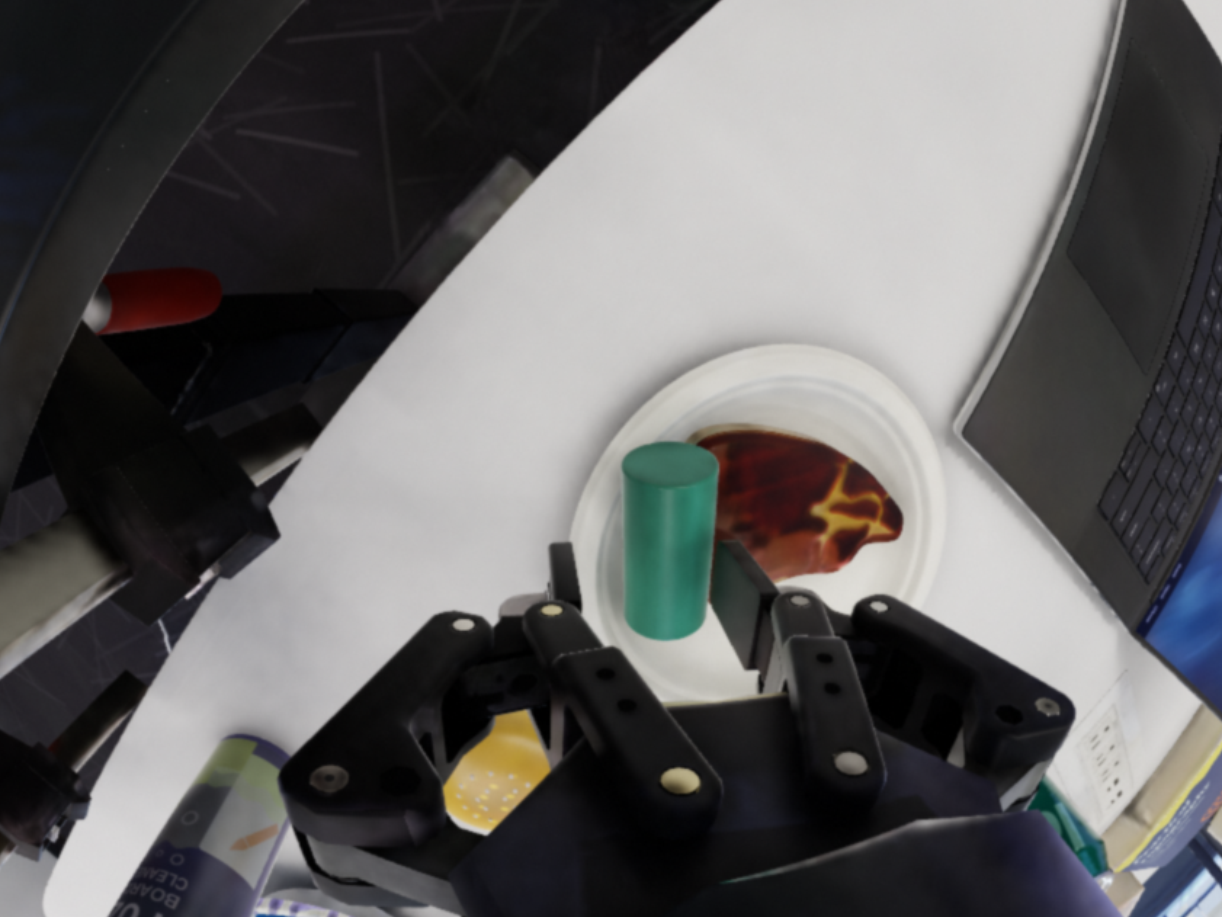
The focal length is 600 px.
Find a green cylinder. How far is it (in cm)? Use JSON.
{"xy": [677, 536], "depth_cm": 16.7}
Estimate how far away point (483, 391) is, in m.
0.200
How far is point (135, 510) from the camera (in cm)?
10.3
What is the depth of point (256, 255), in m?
0.908
